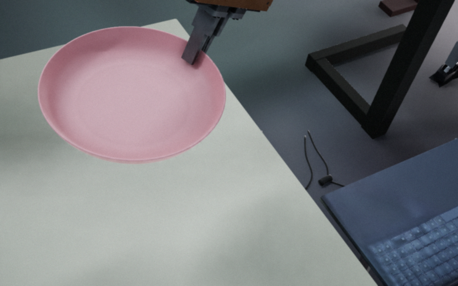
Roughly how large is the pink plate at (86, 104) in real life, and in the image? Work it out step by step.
Actual size ≈ 19.4 cm
Opposite edges: (37, 95), (225, 95)
Apparent size = 225 - 37 = 188 px
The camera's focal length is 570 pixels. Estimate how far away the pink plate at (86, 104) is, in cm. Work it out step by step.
Distance = focal length × actual size / apparent size = 570 × 19.4 / 188 = 58.8 cm
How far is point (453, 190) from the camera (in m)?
1.061
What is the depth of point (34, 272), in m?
0.698
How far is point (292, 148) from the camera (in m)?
1.886
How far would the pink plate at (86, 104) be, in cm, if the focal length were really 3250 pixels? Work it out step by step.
Distance = focal length × actual size / apparent size = 3250 × 19.4 / 188 = 335.4 cm
